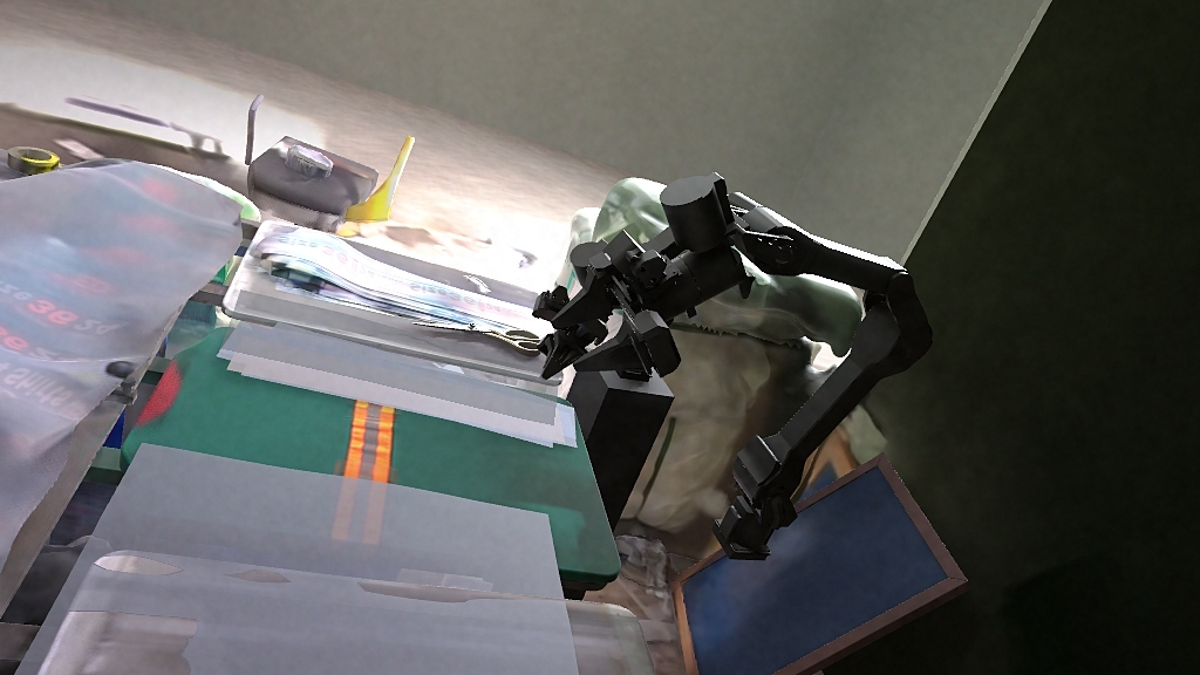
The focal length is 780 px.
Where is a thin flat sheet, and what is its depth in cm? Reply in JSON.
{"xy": [370, 361], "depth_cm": 112.3}
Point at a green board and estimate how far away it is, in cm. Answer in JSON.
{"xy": [217, 400], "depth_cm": 97.6}
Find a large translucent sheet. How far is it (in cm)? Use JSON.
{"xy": [218, 498], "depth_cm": 83.2}
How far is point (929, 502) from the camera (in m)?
1.90
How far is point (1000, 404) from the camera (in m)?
1.77
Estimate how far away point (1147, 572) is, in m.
1.39
